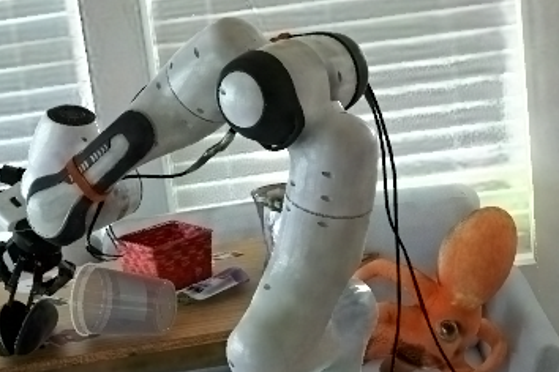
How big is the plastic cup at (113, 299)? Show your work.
Physical size ≈ 16.7 cm
Edges: (71, 299), (176, 299)
Size in the image = 176 − 71 = 105 px
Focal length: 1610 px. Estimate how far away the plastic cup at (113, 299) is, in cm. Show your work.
Depth = focal length × physical size / size in the image = 1610 × 16.7 / 105 = 256.1 cm
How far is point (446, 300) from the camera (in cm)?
345.4
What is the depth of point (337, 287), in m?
1.994
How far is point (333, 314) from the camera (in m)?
2.055
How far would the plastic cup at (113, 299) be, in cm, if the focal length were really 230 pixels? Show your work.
Depth = focal length × physical size / size in the image = 230 × 16.7 / 105 = 36.6 cm
